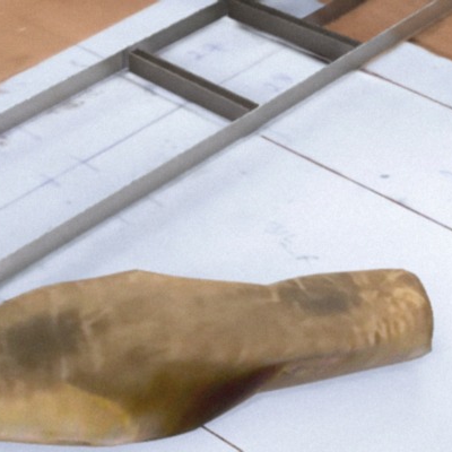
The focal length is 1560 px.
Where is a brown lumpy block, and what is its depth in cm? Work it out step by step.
Pixel: (57, 381)
Edge pixels: (171, 275), (198, 428)
Span in pixels = sqrt((198 - 171)^2 + (428 - 275)^2) = 155 px
Actual span ≈ 4.6 cm
Distance = focal length * actual span / span in pixels = 1560 * 4.6 / 155 = 46.3 cm
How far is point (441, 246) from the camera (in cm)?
53.7
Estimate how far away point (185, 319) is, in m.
0.450
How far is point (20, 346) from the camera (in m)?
0.450
